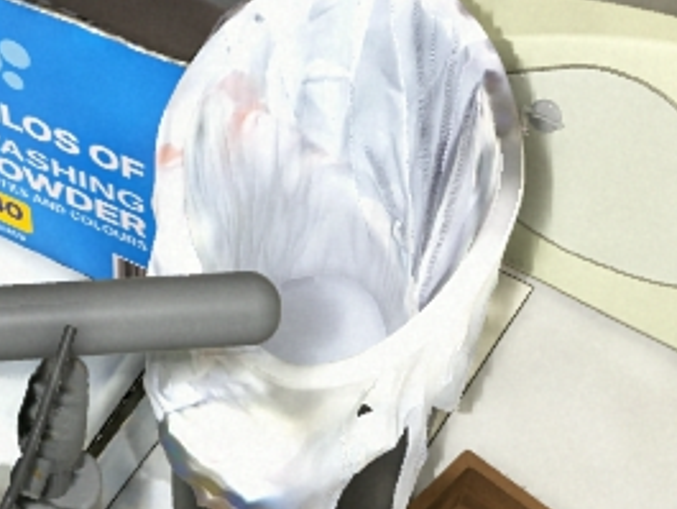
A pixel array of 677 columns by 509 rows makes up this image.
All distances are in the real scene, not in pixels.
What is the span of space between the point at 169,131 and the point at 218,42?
6.6cm

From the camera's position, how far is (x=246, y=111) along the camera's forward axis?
1.210 meters

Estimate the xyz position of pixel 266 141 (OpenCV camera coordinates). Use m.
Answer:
(-0.040, -0.063, 1.241)

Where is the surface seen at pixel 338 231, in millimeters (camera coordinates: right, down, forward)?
(0, -14, 1354)

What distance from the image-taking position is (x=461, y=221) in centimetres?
118.5

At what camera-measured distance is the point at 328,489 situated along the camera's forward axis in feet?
3.694

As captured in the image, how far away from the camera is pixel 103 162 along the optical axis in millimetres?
1303

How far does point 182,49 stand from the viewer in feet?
4.729

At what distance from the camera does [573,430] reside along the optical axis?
4.490 feet

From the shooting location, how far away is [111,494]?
131.3 centimetres

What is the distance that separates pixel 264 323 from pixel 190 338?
3.0 centimetres

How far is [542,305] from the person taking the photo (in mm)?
1423
